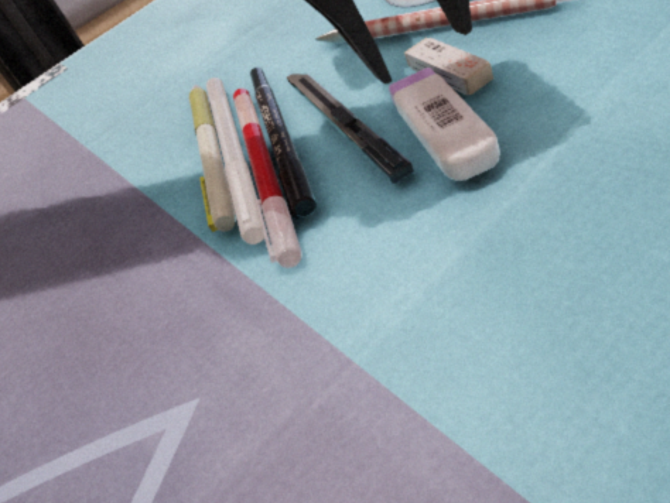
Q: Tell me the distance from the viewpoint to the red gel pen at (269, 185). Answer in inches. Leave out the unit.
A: 12.2
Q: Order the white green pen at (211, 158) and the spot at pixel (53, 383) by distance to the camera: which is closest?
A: spot at pixel (53, 383)
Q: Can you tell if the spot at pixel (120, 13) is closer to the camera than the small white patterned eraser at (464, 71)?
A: no
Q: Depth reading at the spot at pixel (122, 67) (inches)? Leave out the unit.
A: 19.3
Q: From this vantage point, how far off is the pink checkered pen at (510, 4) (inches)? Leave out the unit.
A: 13.9
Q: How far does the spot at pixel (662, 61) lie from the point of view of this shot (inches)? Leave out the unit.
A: 11.6
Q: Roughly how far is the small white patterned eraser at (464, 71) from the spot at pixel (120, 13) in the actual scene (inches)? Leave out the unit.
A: 47.8
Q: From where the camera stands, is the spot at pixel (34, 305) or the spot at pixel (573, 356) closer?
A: spot at pixel (573, 356)
